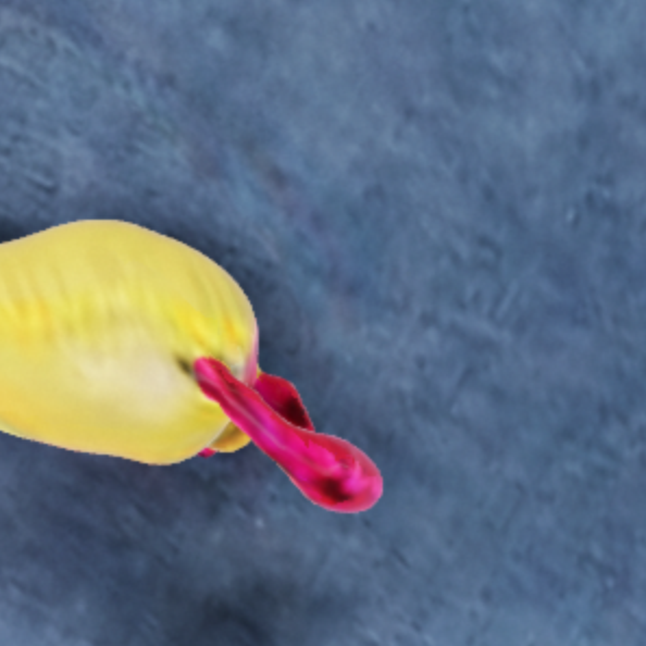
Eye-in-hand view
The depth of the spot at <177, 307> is 4.6 inches.
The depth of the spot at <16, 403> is 4.6 inches.
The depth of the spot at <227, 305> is 4.9 inches.
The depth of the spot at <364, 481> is 4.8 inches.
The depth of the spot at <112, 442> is 4.7 inches.
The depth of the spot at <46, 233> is 4.8 inches.
